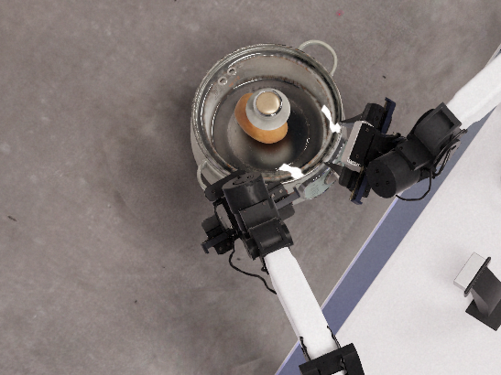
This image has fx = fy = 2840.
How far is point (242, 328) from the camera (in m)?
4.526
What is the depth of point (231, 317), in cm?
453.0
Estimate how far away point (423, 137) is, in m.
4.208
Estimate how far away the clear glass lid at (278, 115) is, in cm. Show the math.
True size ≈ 23.7 cm
Edge pixels: (196, 93), (340, 133)
Size in the image = √((340 − 196)² + (133 − 93)²) = 149 px
Distance from the camera = focal length × true size / size in the image = 2840 × 23.7 / 149 = 451.7 cm
